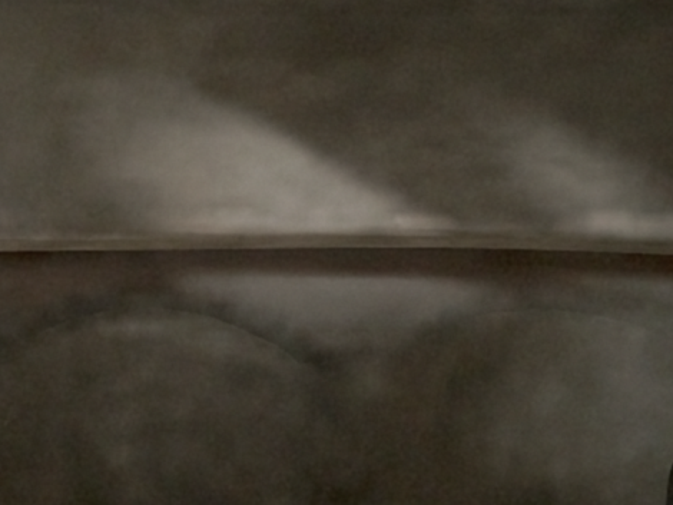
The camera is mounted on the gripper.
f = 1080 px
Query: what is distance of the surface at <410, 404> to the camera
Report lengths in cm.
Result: 13 centimeters
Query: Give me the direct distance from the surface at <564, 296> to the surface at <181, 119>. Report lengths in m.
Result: 0.05 meters
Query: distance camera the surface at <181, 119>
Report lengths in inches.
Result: 5 inches
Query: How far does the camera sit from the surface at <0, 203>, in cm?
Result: 12 centimeters
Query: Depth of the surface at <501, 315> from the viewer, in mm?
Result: 131 millimeters
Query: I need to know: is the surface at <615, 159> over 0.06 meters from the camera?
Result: yes
